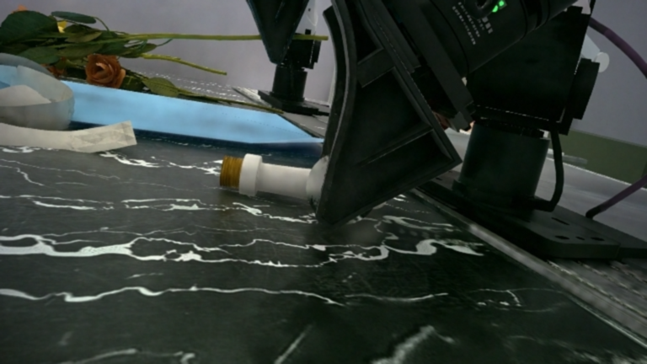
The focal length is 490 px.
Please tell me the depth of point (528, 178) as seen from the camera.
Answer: The depth is 387 mm.
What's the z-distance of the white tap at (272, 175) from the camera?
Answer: Its depth is about 316 mm.
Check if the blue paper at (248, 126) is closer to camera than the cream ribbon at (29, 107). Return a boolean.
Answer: False
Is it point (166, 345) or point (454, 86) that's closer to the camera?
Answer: That's point (166, 345).
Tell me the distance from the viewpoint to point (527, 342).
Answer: Maybe 198 mm.
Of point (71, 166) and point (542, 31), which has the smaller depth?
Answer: It's point (71, 166).
